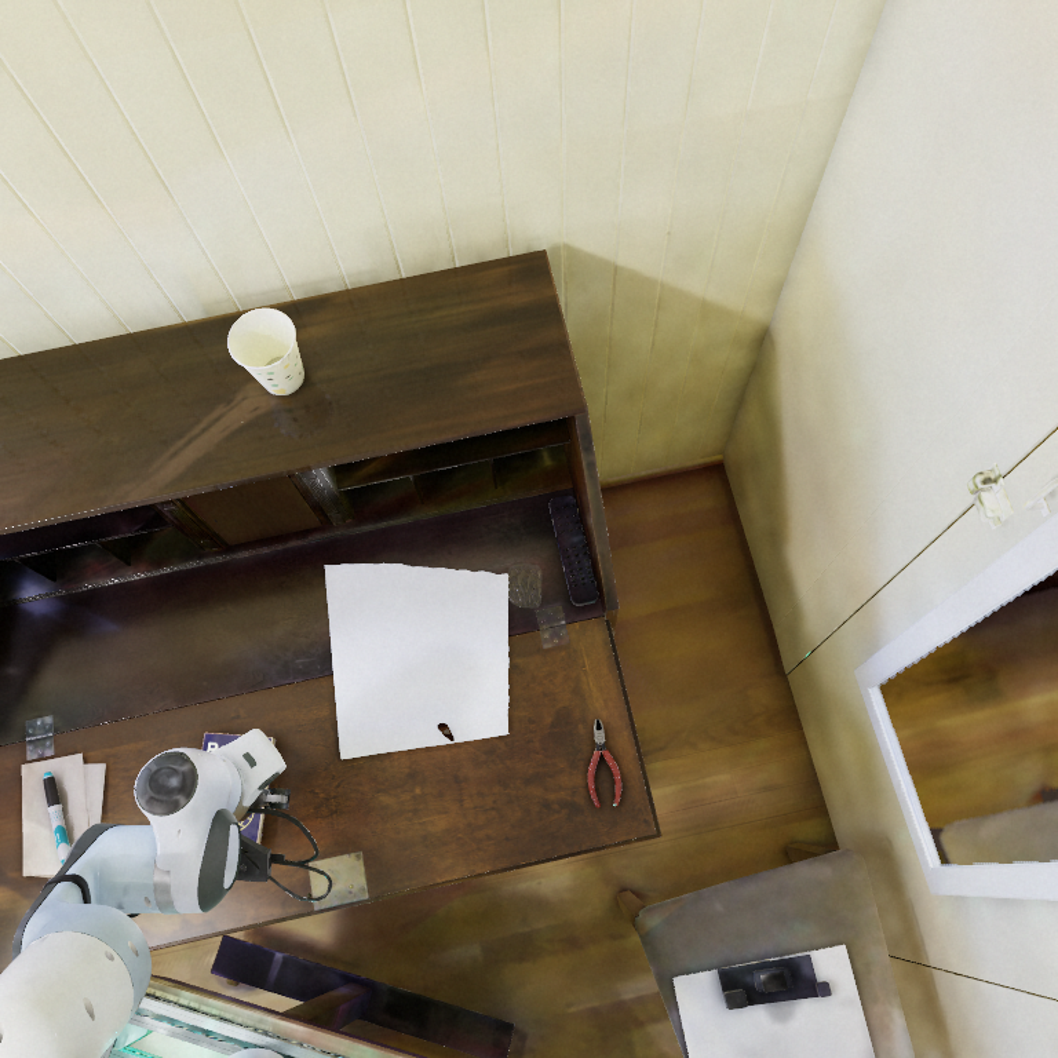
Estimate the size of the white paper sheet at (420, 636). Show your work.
Real span ≈ 28.3 cm
Endpoints: (415, 566), (428, 746)
Span in pixels = √((428 - 415)² + (746 - 566)²) = 180 px
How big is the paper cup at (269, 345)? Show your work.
Real span ≈ 12.1 cm
Endpoints: (239, 318), (304, 377)
Span in pixels = √((304 - 239)² + (377 - 318)²) = 88 px
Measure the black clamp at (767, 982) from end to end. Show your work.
Real span ≈ 15.7 cm
Endpoints: (722, 988), (815, 976)
Span in pixels = √((815 - 722)² + (988 - 976)²) = 94 px
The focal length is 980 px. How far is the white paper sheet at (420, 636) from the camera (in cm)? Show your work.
Depth = focal length × real span / span in pixels = 980 × 28.3 / 180 = 154.1 cm
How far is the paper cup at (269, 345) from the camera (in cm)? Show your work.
Depth = focal length × real span / span in pixels = 980 × 12.1 / 88 = 134.8 cm
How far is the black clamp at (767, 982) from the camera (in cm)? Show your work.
Depth = focal length × real span / span in pixels = 980 × 15.7 / 94 = 163.7 cm
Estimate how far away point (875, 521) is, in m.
1.556
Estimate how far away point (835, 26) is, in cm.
119.9
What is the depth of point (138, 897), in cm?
106.6
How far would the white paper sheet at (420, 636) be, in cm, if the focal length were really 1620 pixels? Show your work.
Depth = focal length × real span / span in pixels = 1620 × 28.3 / 180 = 254.7 cm
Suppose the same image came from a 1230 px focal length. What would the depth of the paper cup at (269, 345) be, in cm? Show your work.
Depth = focal length × real span / span in pixels = 1230 × 12.1 / 88 = 169.1 cm
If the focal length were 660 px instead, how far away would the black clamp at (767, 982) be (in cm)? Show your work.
Depth = focal length × real span / span in pixels = 660 × 15.7 / 94 = 110.2 cm
